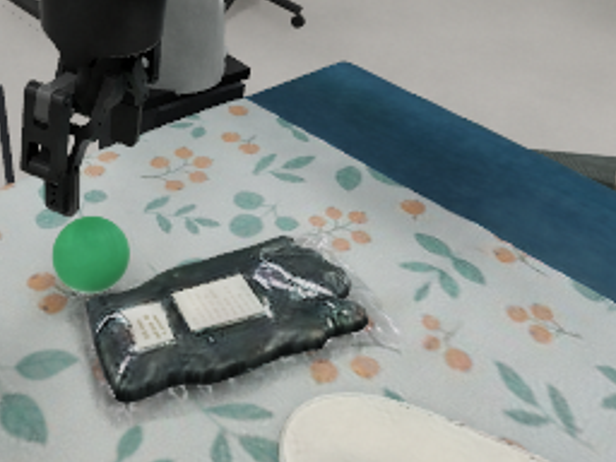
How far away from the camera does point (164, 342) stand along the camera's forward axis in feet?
1.50

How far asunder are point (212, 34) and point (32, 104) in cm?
44.8

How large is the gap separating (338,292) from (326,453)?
0.14m

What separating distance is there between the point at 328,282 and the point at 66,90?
276 millimetres

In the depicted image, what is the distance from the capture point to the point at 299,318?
1.643 ft

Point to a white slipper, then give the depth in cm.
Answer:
(333, 458), 43.5 cm

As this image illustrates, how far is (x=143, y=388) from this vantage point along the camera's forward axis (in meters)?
0.43

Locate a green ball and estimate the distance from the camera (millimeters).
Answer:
(102, 268), 470 millimeters

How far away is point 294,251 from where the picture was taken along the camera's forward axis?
0.56 metres

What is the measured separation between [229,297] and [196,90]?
1.129 feet

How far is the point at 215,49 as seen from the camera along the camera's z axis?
0.76 m

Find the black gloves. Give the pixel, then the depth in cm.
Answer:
(121,350), 44.5 cm

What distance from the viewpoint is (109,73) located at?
0.37 meters

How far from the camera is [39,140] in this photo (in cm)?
33.8

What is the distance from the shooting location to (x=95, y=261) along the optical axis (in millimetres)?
466

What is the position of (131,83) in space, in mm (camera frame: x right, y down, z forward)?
(-122, -100, 410)

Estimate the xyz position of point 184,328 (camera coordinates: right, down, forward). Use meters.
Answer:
(-0.095, 0.070, 0.470)
